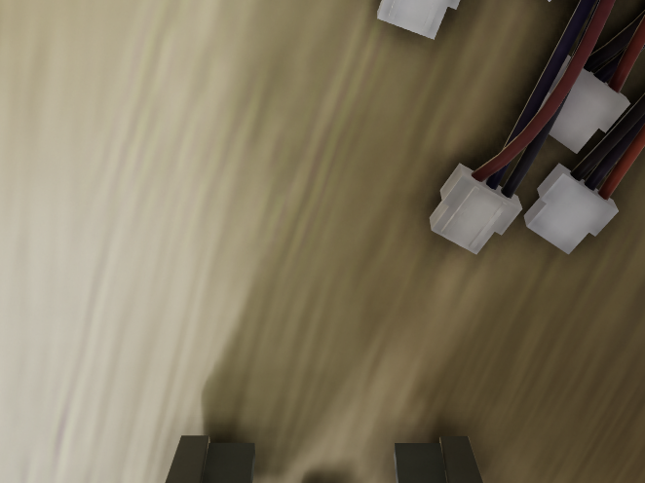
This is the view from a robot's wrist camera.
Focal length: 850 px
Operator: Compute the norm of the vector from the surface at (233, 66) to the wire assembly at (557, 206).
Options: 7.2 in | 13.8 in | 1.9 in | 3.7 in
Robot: 1.9 in
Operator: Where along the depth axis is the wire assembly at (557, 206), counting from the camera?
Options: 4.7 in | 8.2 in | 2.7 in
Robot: 4.7 in
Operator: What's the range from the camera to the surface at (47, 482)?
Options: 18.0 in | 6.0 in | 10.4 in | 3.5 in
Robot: 6.0 in
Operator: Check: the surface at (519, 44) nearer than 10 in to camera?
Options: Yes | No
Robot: Yes
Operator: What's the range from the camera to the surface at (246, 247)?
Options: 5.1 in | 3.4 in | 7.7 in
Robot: 5.1 in
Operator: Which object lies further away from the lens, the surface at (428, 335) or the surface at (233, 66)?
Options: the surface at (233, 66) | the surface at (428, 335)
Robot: the surface at (428, 335)
